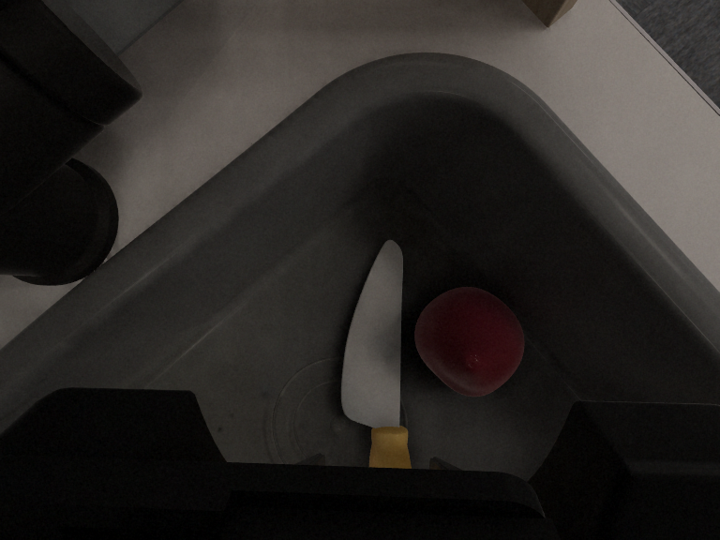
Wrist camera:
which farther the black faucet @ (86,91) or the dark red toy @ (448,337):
The dark red toy
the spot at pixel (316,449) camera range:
6.6 inches
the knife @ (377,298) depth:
6.5 inches
